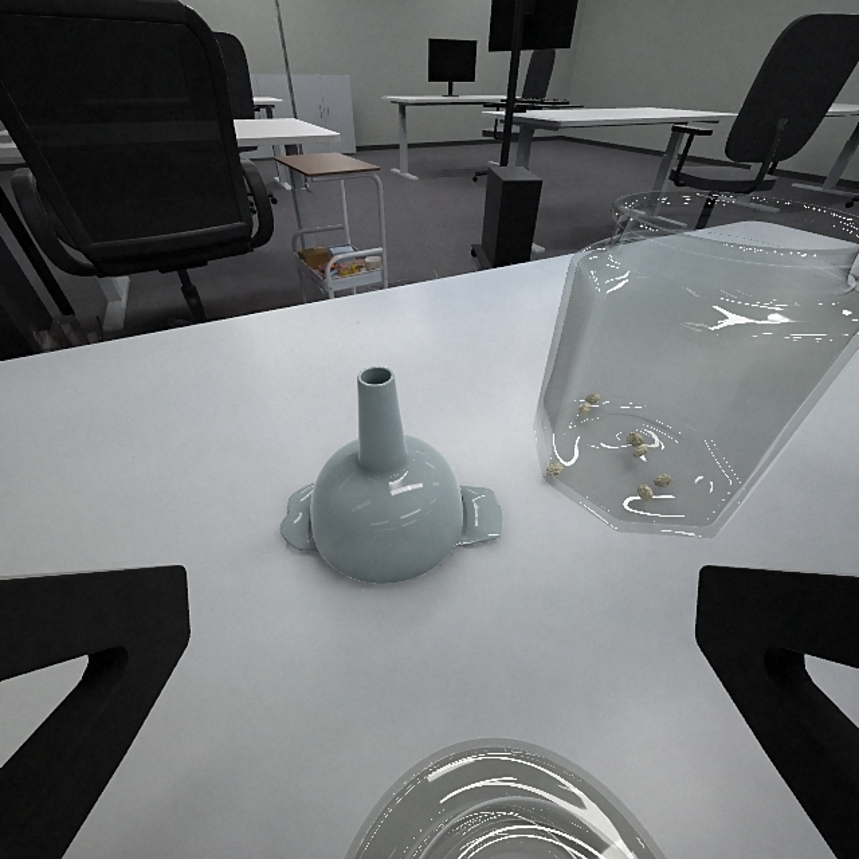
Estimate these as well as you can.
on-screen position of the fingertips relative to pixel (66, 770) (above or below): above
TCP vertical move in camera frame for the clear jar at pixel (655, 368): up
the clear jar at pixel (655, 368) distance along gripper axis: 9 centimeters
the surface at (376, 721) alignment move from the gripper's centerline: left: 2 centimeters / down: 8 centimeters
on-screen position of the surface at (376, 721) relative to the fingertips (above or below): below
